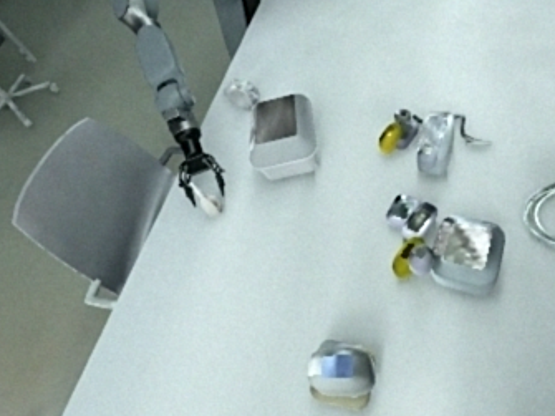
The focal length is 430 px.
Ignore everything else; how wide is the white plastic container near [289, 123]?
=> 6.4 inches.
